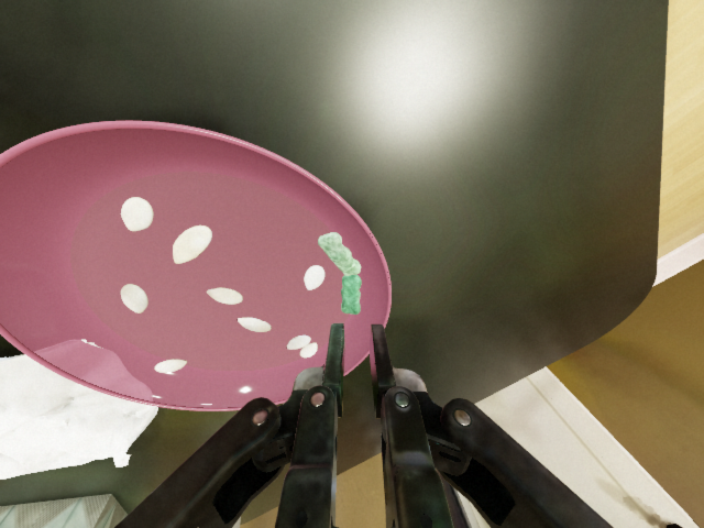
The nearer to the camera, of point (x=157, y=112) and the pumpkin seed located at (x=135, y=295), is point (x=157, y=112).
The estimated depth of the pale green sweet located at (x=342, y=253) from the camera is 118 millimeters.
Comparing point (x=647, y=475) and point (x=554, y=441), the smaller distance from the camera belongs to point (x=647, y=475).
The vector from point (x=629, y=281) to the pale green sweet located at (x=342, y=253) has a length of 267 millimeters.
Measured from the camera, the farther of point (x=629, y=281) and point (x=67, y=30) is point (x=629, y=281).
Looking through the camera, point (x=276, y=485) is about 345 millimeters away.
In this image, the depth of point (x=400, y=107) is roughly 96 millimeters.
